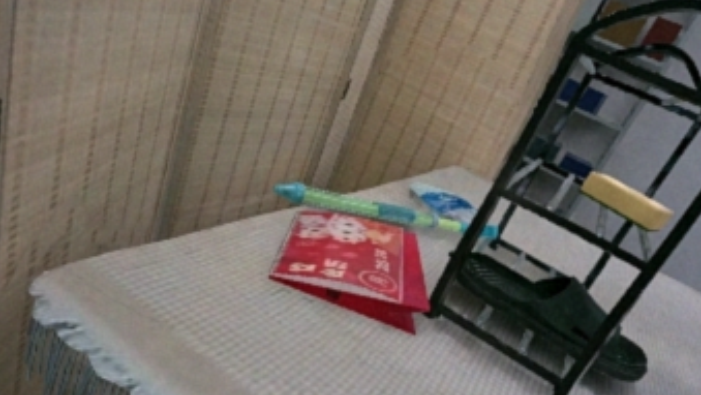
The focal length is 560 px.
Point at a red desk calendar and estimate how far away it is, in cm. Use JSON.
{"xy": [375, 290], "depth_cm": 61.5}
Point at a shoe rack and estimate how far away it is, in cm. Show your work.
Pixel: (571, 56)
Edge pixels: (523, 128), (686, 231)
Size in the image = √((686 - 523)² + (231 - 128)²) = 193 px
Physical size ≈ 18.3 cm
Depth = focal length × physical size / size in the image = 560 × 18.3 / 193 = 53.1 cm
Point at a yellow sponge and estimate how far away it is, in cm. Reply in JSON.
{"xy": [652, 220], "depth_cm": 72.2}
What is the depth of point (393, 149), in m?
1.687
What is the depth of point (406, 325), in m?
0.633
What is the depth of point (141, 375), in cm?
41.9
